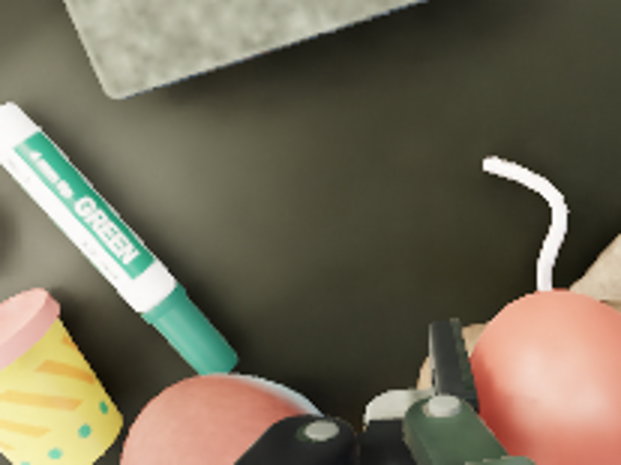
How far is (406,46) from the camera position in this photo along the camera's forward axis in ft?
0.892

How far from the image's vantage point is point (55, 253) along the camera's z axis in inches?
12.54

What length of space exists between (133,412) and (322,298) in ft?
0.309

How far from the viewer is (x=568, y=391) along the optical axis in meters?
0.130

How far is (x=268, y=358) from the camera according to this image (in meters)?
0.321

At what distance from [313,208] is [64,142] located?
9.2cm

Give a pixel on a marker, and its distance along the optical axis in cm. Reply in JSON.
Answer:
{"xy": [34, 154], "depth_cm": 28.8}

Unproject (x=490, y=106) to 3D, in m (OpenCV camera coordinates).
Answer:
(0.063, -0.044, 0.274)

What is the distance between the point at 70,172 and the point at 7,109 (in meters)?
0.029

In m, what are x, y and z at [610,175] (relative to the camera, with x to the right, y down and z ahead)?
(0.108, -0.021, 0.275)

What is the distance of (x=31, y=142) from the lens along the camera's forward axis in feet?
0.947

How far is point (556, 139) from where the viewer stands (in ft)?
0.899

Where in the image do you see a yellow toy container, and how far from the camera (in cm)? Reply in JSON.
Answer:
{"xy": [46, 412], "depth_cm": 29.6}

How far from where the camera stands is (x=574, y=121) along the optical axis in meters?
0.271

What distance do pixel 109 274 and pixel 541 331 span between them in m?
0.196

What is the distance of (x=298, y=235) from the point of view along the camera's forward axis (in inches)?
11.86

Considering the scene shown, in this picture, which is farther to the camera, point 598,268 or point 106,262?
point 106,262
